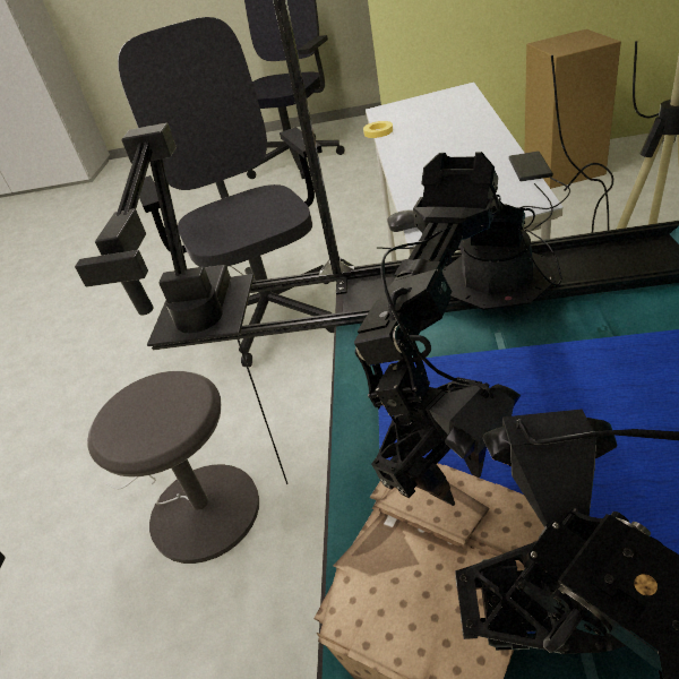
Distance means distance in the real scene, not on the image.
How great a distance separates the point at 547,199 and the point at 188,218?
1408mm

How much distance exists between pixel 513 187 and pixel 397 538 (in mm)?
1134

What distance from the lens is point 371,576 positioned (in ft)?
2.16

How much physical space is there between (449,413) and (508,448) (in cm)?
14.9

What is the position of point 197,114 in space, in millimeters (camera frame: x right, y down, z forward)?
(-533, -843, 2224)

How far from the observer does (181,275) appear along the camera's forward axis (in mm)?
1184

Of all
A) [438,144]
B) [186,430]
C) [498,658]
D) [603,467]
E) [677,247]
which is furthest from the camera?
[438,144]

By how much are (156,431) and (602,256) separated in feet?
3.62

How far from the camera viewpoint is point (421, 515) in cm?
69.5

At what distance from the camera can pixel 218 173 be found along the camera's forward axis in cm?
233.7

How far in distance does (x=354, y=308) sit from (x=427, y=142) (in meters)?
0.89

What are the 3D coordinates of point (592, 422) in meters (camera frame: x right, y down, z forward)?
(0.177, 0.058, 0.414)

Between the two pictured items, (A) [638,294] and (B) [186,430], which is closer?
(A) [638,294]

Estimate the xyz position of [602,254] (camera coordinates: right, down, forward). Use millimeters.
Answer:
(544, -177, 1230)

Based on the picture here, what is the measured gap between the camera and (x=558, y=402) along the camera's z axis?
2.694 ft

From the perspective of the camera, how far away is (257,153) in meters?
2.36

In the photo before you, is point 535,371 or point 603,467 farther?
point 535,371

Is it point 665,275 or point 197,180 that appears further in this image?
point 197,180

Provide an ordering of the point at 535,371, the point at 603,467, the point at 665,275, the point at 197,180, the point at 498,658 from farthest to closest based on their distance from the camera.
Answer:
the point at 197,180
the point at 665,275
the point at 535,371
the point at 603,467
the point at 498,658

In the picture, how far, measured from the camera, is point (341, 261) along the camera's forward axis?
51.04 inches

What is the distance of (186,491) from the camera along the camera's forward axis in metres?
1.71

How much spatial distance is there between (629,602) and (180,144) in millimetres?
2268

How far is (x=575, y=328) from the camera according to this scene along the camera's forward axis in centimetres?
106.7
